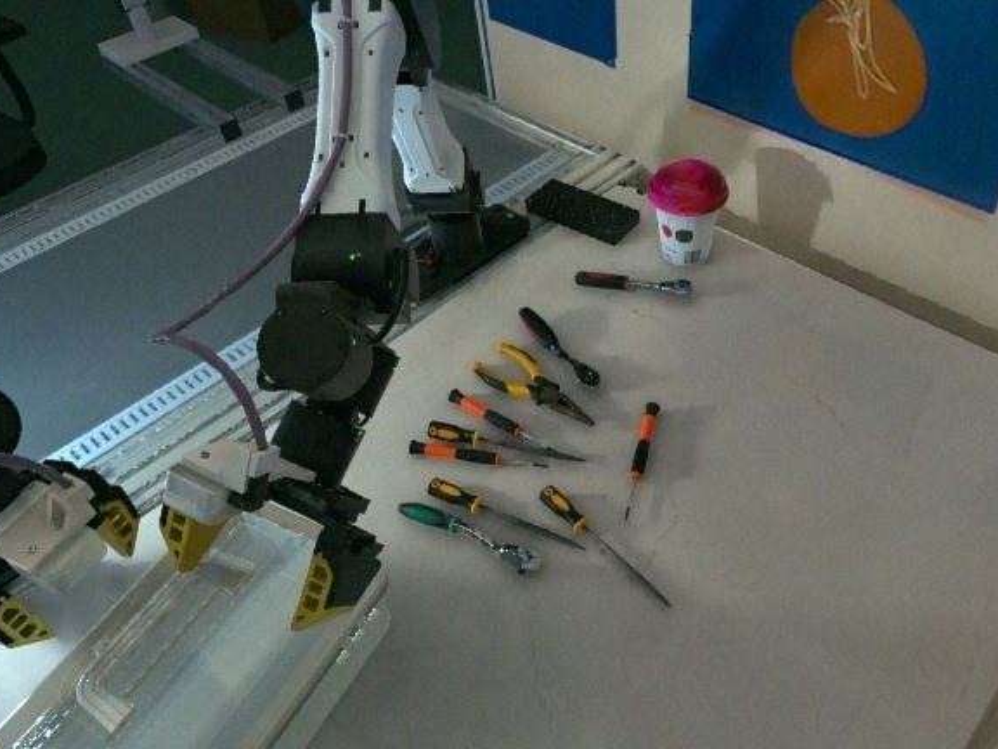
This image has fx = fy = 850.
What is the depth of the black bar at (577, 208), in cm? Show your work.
Actual span ≈ 15.2 cm
Edges: (533, 191), (632, 230)
Span in pixels = √((632 − 533)² + (230 − 191)²) = 106 px
Depth = focal length × actual span / span in pixels = 850 × 15.2 / 106 = 121.9 cm
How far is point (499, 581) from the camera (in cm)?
77.2
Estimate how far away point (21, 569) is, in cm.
55.5
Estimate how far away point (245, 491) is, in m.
0.520
